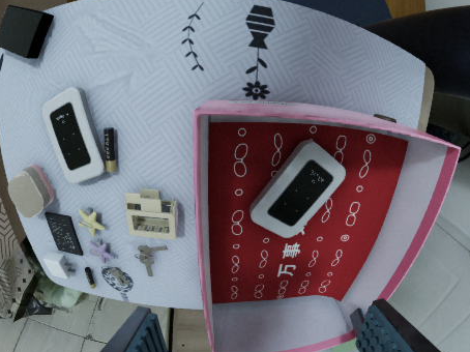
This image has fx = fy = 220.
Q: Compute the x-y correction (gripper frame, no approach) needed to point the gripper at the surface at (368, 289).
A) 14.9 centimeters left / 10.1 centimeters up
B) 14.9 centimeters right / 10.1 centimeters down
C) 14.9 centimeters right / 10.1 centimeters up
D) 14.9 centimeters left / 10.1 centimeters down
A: B) 14.9 centimeters right / 10.1 centimeters down
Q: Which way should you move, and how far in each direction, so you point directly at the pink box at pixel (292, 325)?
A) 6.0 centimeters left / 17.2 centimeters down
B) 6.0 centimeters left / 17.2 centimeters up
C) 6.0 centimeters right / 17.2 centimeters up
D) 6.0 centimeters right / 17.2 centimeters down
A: D) 6.0 centimeters right / 17.2 centimeters down
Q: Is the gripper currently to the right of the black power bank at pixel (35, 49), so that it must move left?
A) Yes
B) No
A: A) Yes
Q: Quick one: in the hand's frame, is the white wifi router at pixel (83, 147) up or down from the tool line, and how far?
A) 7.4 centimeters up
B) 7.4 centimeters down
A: A) 7.4 centimeters up
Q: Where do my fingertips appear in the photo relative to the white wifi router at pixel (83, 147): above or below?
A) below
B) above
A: A) below
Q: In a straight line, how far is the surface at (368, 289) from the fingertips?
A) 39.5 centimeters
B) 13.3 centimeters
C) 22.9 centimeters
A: C) 22.9 centimeters
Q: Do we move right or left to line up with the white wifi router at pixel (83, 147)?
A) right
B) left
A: B) left
